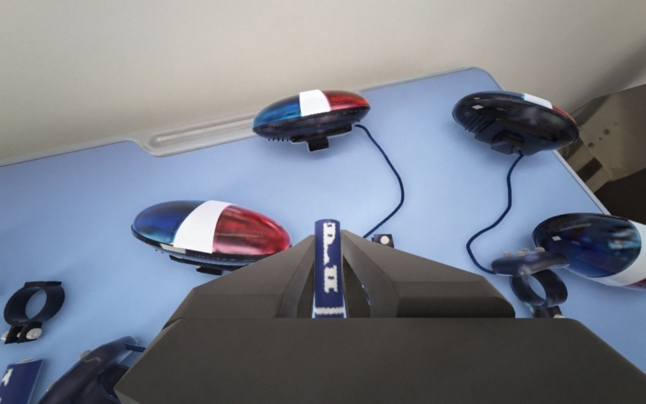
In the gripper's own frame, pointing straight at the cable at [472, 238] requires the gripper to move down.
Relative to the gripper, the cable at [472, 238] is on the right.
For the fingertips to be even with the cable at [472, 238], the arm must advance 7cm.
